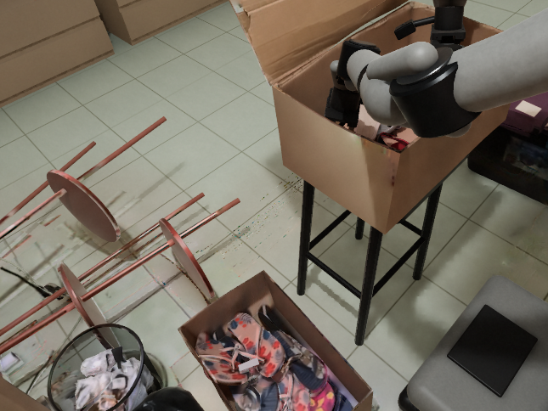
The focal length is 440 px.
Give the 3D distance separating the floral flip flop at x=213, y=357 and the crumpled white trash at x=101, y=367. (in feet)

1.0 ft.

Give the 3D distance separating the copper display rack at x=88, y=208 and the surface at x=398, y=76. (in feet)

3.9 ft.

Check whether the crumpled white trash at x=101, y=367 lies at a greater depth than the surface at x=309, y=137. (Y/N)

Y.

